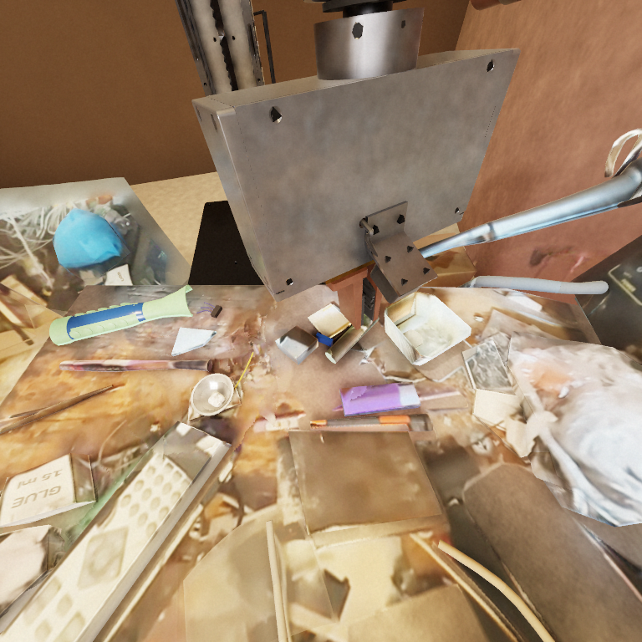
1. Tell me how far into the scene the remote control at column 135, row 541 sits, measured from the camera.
0.162 meters
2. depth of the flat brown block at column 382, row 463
0.192 meters
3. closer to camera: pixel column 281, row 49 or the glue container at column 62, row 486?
the glue container at column 62, row 486
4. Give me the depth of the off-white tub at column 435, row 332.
0.262 meters
